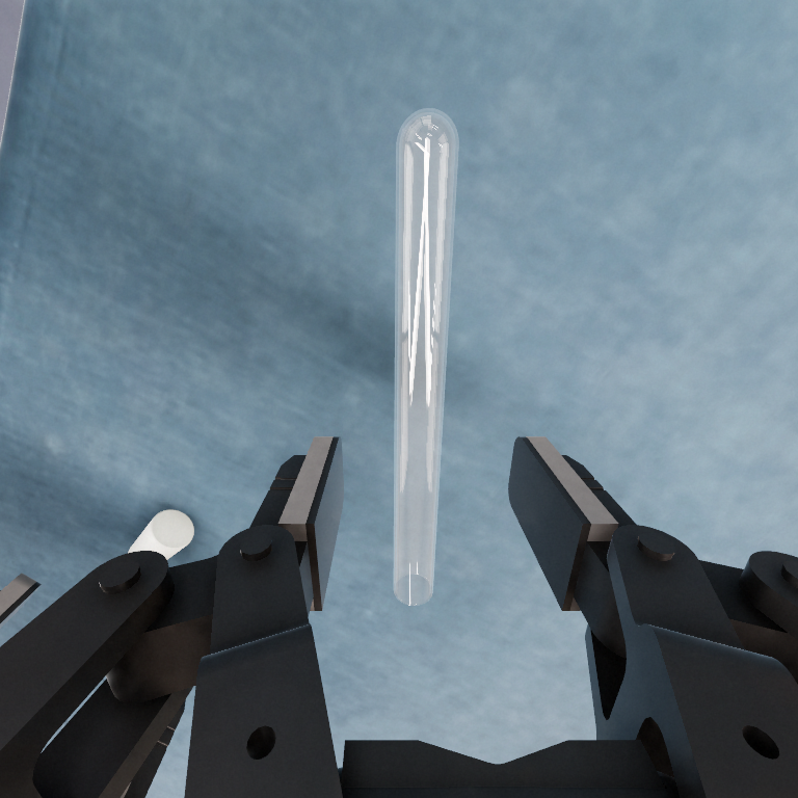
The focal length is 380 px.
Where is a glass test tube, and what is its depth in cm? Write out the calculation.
Position in the image: (415, 432)
Edge pixels: (423, 603), (427, 108)
Size in the image = √((427 - 423)² + (603 - 108)²) = 495 px
Actual size ≈ 19.1 cm
Depth = focal length · actual size / size in the image = 380 · 19.1 / 495 = 14.7 cm
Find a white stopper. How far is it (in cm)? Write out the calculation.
Position in the image: (180, 532)
Edge pixels: (146, 525), (179, 550)
Size in the image = √((179 - 146)² + (550 - 525)²) = 41 px
Actual size ≈ 1.8 cm
Depth = focal length · actual size / size in the image = 380 · 1.8 / 41 = 16.7 cm
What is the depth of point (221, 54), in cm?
12.0
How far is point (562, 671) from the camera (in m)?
0.227
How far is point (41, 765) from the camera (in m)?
0.052
